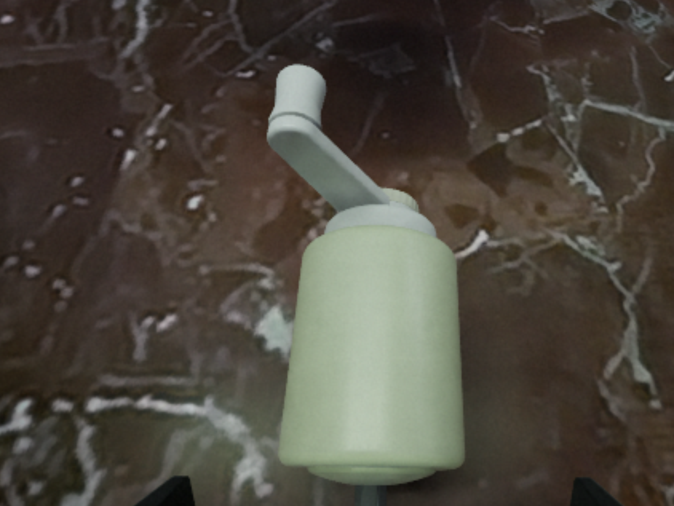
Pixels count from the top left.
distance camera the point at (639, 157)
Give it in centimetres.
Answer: Depth: 21.7 centimetres.
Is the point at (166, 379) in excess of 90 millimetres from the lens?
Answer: yes
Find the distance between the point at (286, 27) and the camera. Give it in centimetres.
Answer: Looks like 28.3 centimetres.
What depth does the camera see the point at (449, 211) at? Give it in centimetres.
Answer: Approximately 21.6 centimetres.
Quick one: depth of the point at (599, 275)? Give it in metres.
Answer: I'd estimate 0.194 metres.
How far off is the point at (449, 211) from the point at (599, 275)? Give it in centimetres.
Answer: It comes to 7.4 centimetres.
